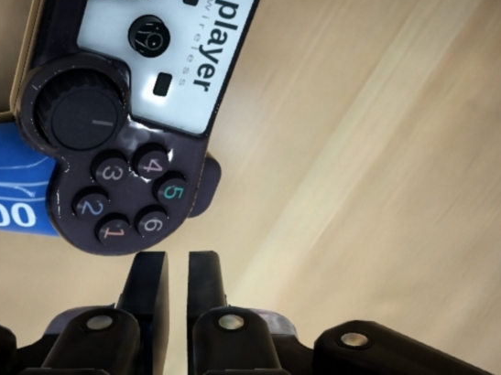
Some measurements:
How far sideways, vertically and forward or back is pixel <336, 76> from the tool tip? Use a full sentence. To bring the fingertips to pixel <336, 76>, the gripper must move 5.6 centimetres right, 4.0 centimetres up and 11.2 centimetres forward.
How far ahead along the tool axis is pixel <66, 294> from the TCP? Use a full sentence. Along where the gripper points, the separation between its tips and pixel <66, 294> is 10.2 centimetres.
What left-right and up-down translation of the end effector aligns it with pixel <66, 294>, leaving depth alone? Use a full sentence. The horizontal and vertical correction to target pixel <66, 294> is 4.9 centimetres left and 4.5 centimetres down.
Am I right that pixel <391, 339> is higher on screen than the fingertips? No.
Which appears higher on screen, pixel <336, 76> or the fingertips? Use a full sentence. Pixel <336, 76> is higher in the frame.
